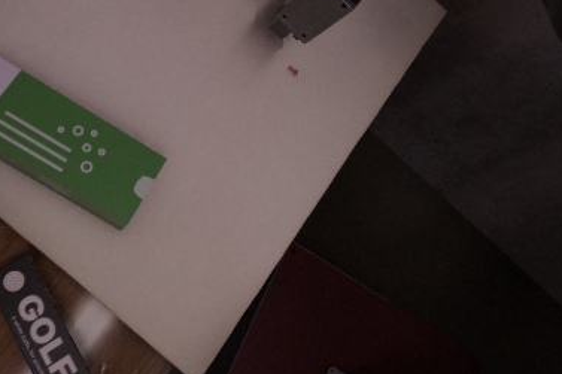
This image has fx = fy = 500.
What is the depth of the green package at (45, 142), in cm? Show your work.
True size: about 8.8 cm
Edge pixels: (26, 175), (71, 100)
Size in the image = sqrt((71 - 26)^2 + (175 - 100)^2) = 87 px
Depth = focal length * true size / size in the image = 500 * 8.8 / 87 = 50.6 cm
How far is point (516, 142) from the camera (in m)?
1.36
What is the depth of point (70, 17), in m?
0.57
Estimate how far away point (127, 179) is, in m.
0.48
